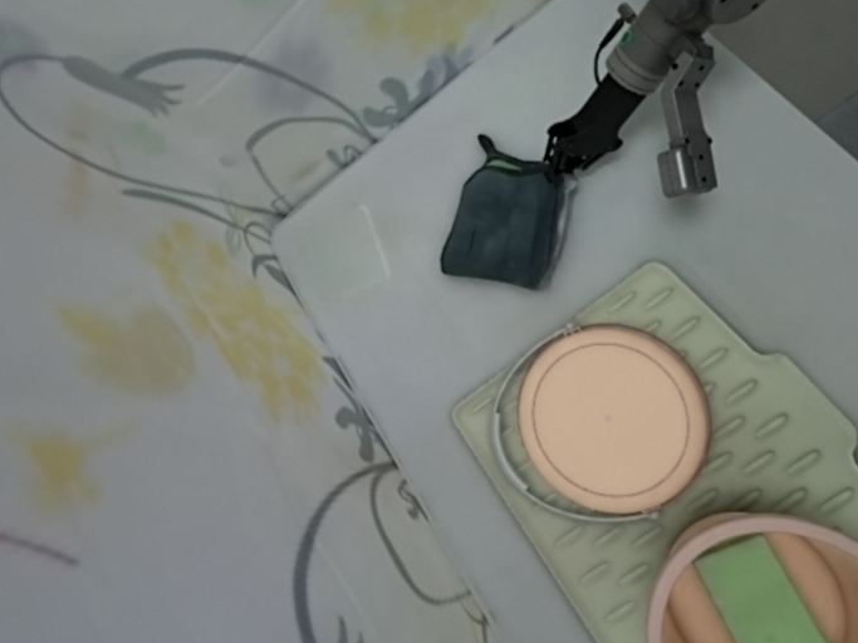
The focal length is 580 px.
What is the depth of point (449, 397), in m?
0.69
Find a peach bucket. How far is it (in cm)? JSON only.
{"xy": [643, 451], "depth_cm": 46.3}
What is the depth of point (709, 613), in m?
0.55
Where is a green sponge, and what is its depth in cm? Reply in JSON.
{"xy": [746, 564], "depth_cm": 52.8}
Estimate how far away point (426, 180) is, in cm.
76.3
